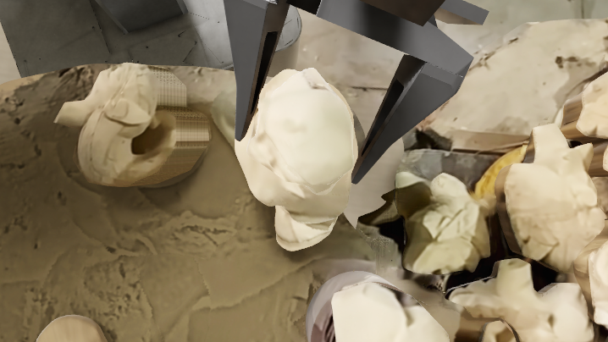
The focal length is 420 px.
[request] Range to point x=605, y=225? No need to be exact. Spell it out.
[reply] Thirty-eight centimetres
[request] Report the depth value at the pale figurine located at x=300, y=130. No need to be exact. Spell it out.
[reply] Twenty centimetres
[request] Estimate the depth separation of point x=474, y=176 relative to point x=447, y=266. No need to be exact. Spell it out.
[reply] Ten centimetres
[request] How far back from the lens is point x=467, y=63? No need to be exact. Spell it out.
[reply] Eighteen centimetres
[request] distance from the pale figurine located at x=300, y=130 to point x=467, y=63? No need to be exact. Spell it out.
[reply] Eight centimetres
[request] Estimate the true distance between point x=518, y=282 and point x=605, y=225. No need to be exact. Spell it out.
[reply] Nine centimetres
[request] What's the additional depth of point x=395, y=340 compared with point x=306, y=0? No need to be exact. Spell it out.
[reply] Six centimetres
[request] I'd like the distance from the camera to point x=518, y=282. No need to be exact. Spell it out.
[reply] Thirty-nine centimetres
